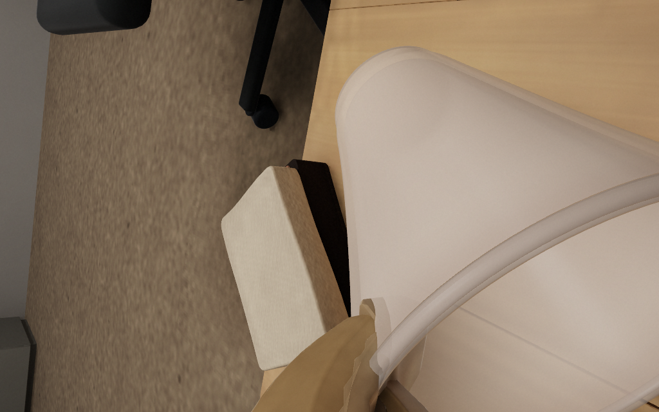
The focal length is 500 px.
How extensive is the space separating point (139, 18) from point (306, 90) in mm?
485

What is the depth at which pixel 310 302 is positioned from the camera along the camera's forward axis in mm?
267

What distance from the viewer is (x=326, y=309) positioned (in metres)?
0.27

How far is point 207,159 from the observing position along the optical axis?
1449 mm

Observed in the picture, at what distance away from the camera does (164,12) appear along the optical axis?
5.706 feet

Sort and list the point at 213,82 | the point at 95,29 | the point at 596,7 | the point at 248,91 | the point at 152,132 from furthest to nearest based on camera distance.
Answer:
1. the point at 152,132
2. the point at 213,82
3. the point at 248,91
4. the point at 95,29
5. the point at 596,7

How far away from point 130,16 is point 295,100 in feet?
1.69

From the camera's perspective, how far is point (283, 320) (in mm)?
286

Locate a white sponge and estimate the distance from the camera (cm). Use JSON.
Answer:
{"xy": [269, 214], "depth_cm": 30.0}

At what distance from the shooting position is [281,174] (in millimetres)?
302

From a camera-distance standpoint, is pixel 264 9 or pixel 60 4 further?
pixel 264 9

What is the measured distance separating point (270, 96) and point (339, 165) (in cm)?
92.7

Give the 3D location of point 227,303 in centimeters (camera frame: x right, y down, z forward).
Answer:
(-27.2, 26.0, 133.0)

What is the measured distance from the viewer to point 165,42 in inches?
67.89

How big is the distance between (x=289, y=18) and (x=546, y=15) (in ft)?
3.34

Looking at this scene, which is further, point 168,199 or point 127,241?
point 127,241

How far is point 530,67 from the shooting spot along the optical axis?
0.23m

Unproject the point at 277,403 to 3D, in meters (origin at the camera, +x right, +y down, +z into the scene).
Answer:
(-0.009, 0.035, 0.089)
